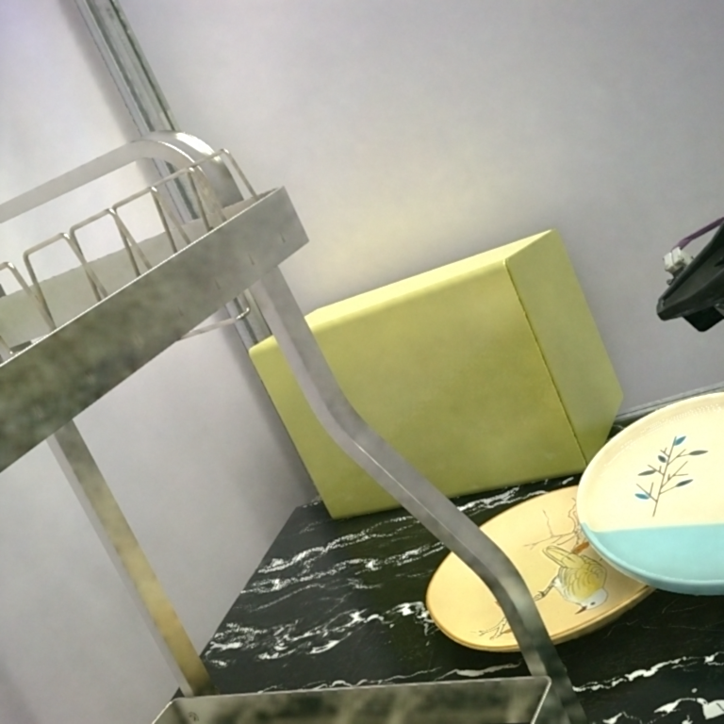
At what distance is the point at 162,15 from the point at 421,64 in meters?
0.274

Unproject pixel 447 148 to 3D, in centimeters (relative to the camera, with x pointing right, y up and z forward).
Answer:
(8.5, 21.2, 107.7)

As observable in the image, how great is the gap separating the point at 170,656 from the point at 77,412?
0.377m

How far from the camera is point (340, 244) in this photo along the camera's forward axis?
45.25 inches

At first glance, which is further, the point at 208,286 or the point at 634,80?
the point at 634,80

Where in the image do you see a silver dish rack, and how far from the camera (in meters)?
[184,287], 0.440 meters

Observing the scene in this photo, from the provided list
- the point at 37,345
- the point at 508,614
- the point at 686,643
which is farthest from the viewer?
the point at 686,643

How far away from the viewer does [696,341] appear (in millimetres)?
1085

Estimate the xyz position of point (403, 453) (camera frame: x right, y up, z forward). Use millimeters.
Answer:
(39, -86, 1015)

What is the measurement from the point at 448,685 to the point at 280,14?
2.333 ft

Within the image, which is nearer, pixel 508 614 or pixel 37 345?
pixel 37 345

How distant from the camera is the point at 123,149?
0.549 meters

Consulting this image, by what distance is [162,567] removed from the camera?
976mm

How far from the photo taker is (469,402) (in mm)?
963

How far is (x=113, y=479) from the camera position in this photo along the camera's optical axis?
95.0 centimetres

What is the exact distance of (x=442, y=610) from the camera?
2.604ft

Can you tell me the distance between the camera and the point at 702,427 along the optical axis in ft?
2.657

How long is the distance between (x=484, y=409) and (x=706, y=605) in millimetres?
303
